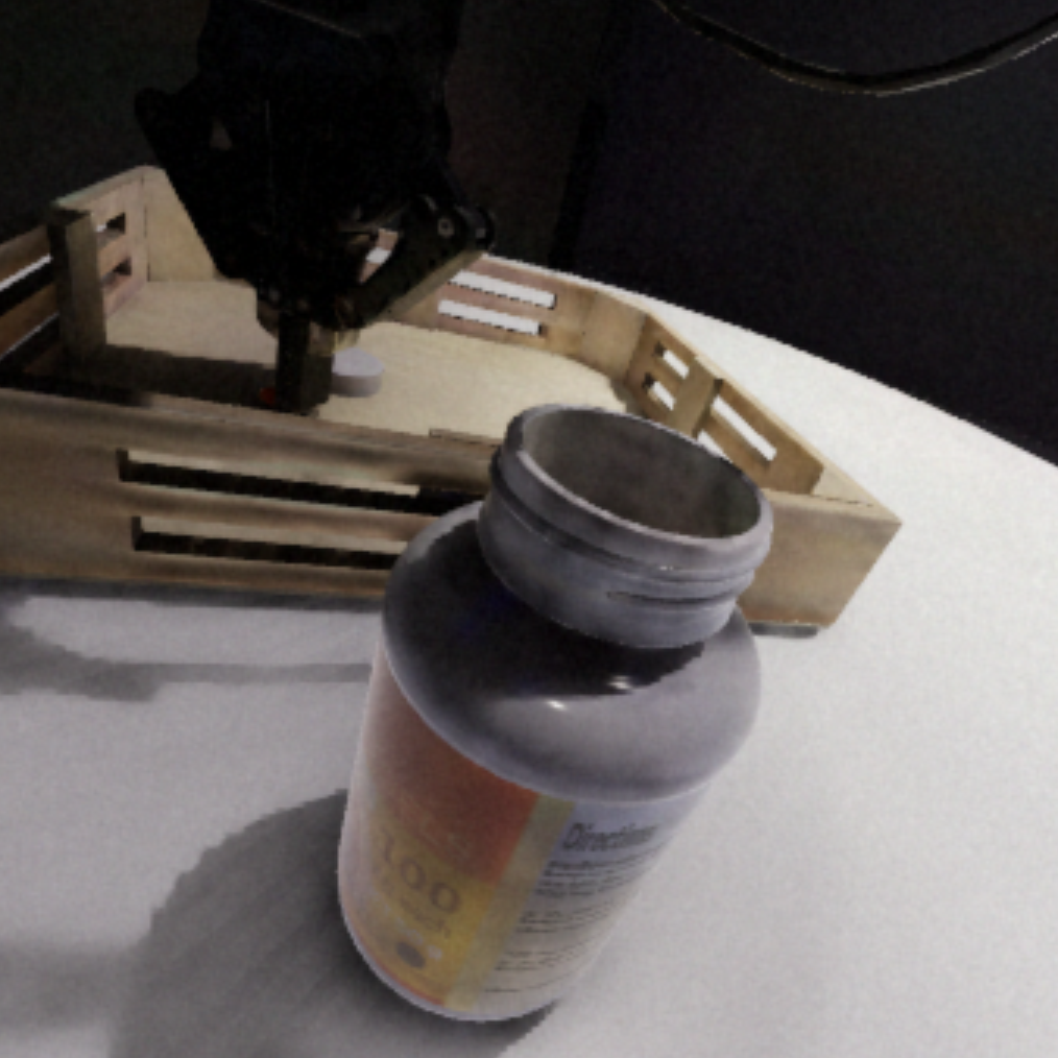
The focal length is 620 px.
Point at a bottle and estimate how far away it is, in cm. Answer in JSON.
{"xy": [558, 759], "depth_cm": 6.7}
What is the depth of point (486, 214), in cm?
20.9
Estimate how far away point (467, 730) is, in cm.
6.9
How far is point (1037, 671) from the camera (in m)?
0.269
